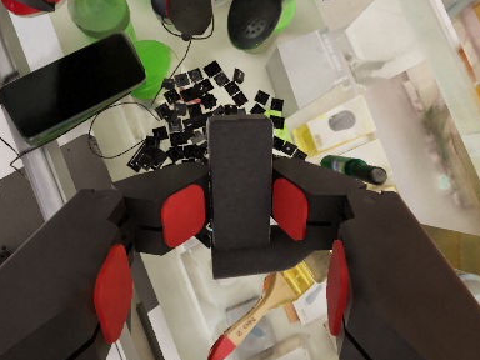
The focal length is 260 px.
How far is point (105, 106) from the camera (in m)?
0.348
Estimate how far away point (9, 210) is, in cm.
69.5
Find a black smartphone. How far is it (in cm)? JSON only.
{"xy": [63, 89], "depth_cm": 33.4}
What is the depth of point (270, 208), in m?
0.175
